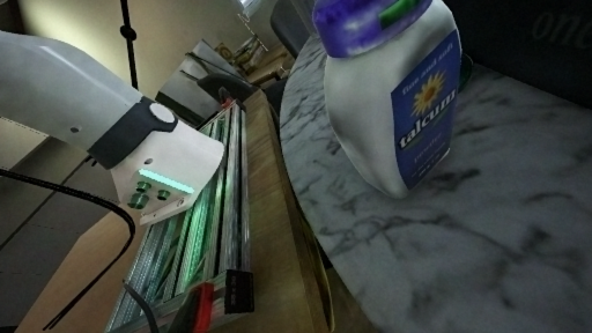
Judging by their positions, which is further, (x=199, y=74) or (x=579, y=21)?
(x=199, y=74)

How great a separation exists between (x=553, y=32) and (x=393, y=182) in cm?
12.8

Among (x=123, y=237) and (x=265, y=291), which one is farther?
(x=123, y=237)

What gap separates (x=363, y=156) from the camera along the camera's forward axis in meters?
0.100

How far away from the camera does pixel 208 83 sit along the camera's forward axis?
0.733 metres

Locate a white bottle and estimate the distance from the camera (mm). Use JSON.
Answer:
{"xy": [408, 76], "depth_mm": 66}

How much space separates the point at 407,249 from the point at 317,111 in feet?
0.683

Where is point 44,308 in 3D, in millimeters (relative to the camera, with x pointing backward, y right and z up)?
(-560, -819, -461)

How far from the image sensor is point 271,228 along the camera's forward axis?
0.231m

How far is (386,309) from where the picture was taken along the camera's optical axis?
0.363ft

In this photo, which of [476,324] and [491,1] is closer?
[476,324]

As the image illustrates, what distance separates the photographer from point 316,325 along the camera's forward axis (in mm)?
154

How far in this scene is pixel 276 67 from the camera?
141.2 cm

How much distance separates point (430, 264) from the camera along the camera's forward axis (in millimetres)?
111

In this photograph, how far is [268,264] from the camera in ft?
0.671

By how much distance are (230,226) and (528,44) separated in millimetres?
309

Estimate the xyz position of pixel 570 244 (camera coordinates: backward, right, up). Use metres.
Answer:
(-0.087, 0.139, -0.039)

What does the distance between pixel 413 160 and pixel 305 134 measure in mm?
161
